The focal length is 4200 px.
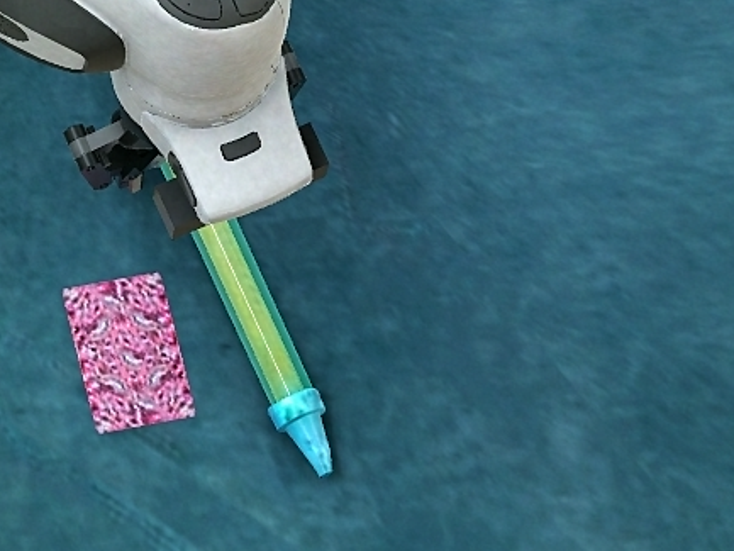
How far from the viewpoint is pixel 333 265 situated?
7.929 ft

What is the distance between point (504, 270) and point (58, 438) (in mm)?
274

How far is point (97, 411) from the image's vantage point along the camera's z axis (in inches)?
93.83

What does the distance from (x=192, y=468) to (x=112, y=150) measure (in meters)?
0.188

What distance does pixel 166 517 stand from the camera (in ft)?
7.779

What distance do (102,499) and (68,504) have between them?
0.019 metres

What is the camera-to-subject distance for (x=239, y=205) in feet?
7.207

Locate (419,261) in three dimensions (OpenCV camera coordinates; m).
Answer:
(0.030, -0.008, 2.421)

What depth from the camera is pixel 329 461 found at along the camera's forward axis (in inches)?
93.20

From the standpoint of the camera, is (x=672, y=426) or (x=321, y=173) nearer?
(x=321, y=173)

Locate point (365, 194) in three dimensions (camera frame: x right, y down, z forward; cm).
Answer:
(-0.1, -4.7, 242.9)

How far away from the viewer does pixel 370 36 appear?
2.455 meters

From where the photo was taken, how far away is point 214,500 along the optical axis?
2.376 metres

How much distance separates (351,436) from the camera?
239.1cm

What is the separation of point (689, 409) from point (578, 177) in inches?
5.94

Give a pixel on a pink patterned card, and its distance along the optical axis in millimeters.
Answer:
(131, 333), 2397 millimeters

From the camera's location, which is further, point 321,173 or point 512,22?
point 512,22
